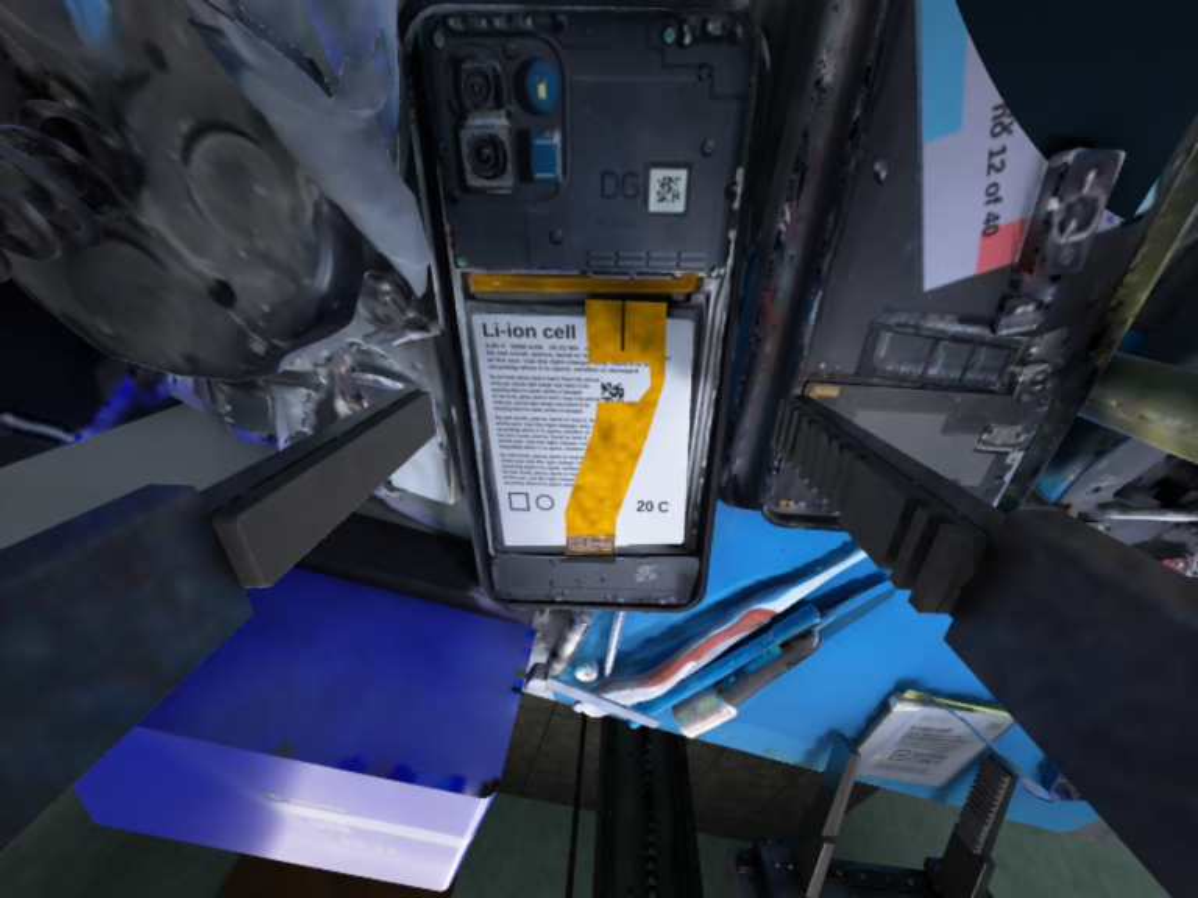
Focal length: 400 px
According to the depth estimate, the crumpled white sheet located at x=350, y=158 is 0.066 m from the camera.
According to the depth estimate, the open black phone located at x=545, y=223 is 0.098 m from the camera.
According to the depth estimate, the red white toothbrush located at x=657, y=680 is 0.186 m from the camera.
